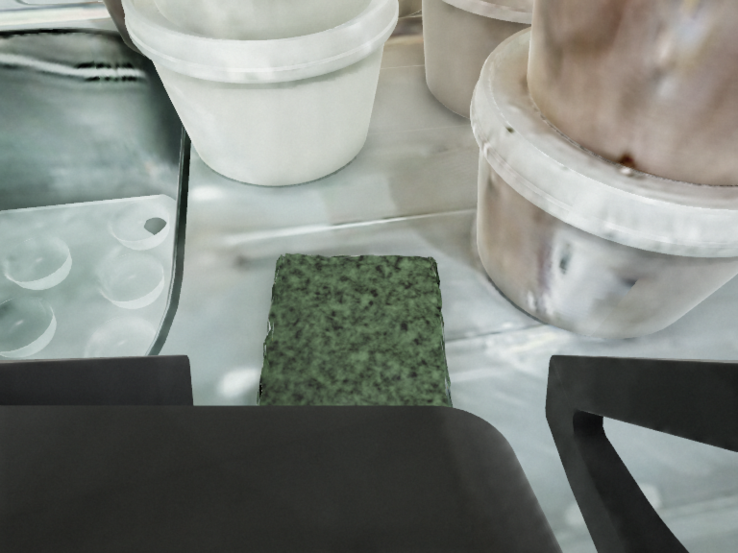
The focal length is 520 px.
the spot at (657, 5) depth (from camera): 11.4 centimetres
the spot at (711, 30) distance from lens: 11.1 centimetres
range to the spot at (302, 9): 18.8 centimetres
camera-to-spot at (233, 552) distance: 2.2 centimetres
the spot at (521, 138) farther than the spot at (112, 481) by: 12.5 centimetres
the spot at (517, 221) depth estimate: 17.4 centimetres
